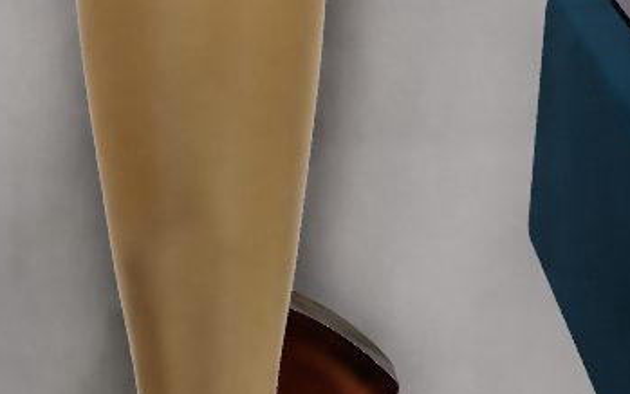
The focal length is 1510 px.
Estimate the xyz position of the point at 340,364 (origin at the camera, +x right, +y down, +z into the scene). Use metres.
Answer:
(0.002, 0.014, 0.124)

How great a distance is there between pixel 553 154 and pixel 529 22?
0.154 feet

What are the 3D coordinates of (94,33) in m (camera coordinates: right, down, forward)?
(-0.016, -0.012, 0.112)

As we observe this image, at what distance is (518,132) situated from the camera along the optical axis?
13.2 cm

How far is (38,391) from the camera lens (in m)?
0.133

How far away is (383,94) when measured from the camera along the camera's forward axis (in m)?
0.131

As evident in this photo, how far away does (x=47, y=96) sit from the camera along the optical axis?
0.422ft

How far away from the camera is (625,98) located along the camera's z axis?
72 mm

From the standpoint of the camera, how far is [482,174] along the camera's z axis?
0.434 feet

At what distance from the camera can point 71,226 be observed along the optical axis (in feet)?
0.429

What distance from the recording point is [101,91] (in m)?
0.112

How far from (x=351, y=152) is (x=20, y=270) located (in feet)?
0.101

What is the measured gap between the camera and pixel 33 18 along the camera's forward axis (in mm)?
127

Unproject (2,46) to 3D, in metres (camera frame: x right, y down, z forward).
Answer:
(-0.027, -0.013, 0.128)
